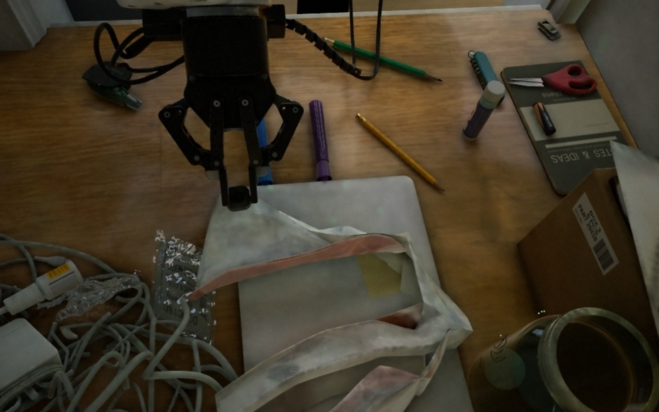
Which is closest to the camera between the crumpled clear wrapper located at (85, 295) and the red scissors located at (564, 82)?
crumpled clear wrapper
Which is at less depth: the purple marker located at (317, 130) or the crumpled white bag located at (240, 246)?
crumpled white bag
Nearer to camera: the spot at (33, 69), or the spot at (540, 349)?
spot at (540, 349)
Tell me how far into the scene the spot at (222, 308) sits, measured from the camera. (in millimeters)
529
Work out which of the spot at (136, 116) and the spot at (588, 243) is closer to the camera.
spot at (588, 243)
